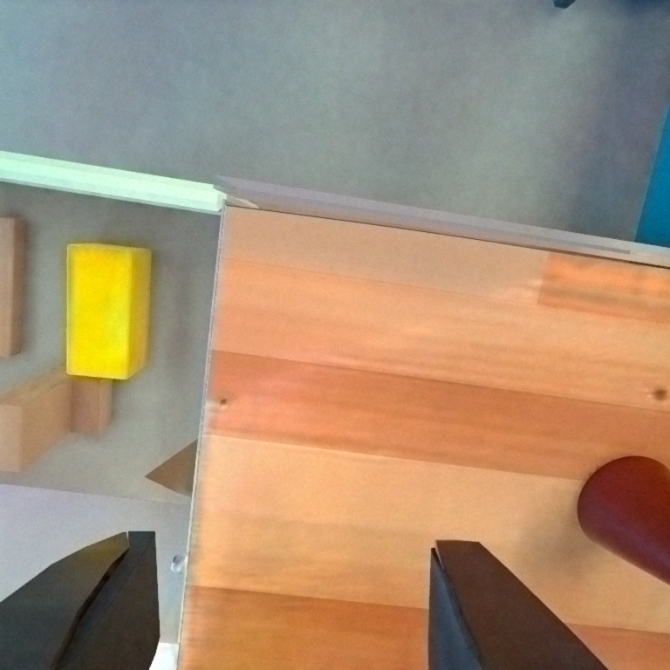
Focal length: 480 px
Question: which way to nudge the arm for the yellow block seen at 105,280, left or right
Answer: left

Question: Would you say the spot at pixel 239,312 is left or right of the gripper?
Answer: left

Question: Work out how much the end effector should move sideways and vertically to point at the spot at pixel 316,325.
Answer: 2 millimeters right and 46 millimeters up

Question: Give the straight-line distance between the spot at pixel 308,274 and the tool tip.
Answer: ~93 millimeters

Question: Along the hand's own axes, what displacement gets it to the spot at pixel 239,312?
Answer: 23 millimeters left, 51 millimeters up and 68 millimeters forward

